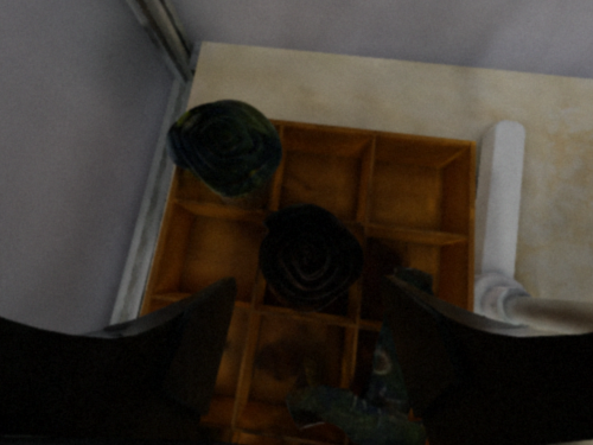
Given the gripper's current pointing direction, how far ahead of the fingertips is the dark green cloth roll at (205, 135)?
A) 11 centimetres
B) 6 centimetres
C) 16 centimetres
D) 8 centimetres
A) 11 centimetres
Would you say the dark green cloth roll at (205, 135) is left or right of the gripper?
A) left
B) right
A) left
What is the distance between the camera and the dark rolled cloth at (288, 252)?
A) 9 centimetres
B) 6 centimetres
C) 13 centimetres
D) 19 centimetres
D) 19 centimetres
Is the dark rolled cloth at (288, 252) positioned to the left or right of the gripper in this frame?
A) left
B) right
A) left
